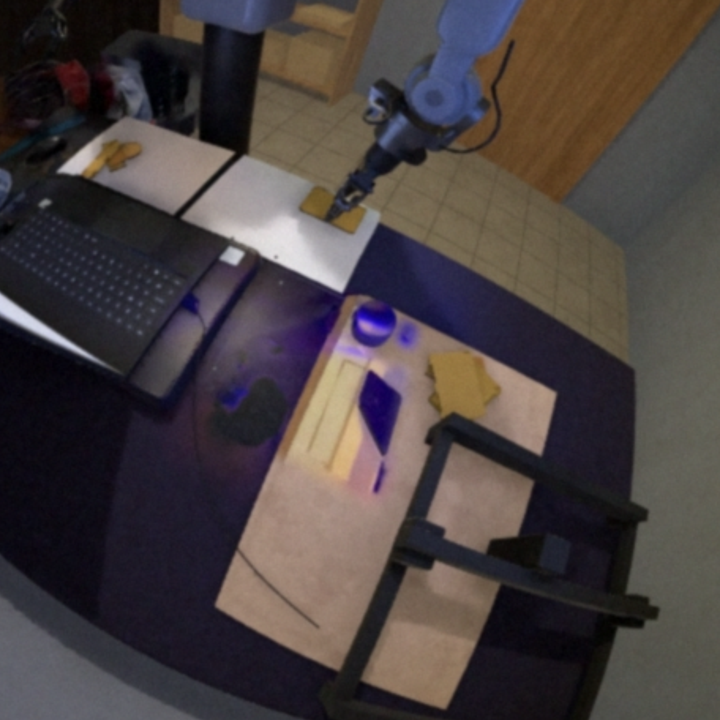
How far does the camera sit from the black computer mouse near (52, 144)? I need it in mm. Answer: Roughly 583 mm from the viewpoint.
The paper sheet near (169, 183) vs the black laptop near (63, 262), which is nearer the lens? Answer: The black laptop sits closer.
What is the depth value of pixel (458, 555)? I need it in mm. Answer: Its depth is about 376 mm.
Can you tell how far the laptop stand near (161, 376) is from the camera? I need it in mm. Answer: About 469 mm from the camera.
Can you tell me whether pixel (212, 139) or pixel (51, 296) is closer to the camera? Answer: That would be pixel (51, 296).
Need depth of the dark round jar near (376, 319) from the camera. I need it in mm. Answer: 568 mm from the camera.
